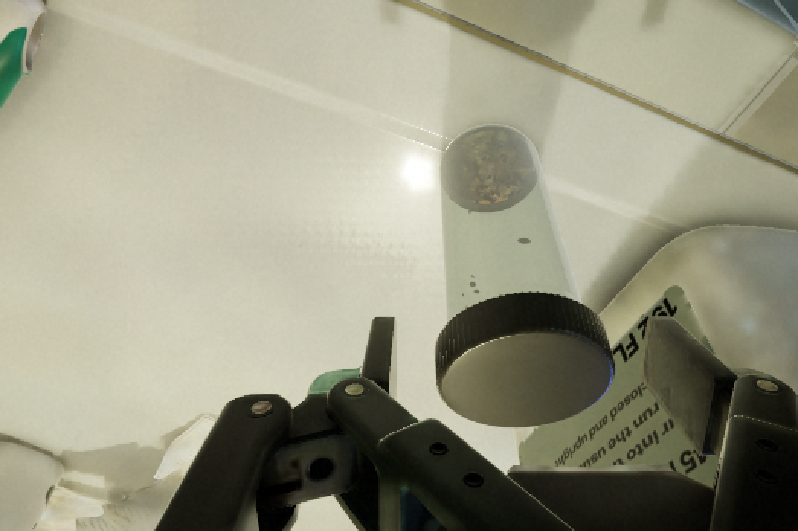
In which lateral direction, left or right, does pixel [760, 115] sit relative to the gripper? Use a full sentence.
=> Relative to the end effector, pixel [760, 115] falls on the right.
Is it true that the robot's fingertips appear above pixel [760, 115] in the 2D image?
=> No.
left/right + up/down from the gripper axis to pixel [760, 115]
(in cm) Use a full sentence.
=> Move the gripper 10.4 centimeters to the right and 6.3 centimeters up.
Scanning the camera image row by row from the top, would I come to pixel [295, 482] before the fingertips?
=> No.
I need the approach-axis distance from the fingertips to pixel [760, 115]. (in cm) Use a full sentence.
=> Depth-wise, along the approach, pixel [760, 115] lies in front of the fingers by 5.8 centimeters.
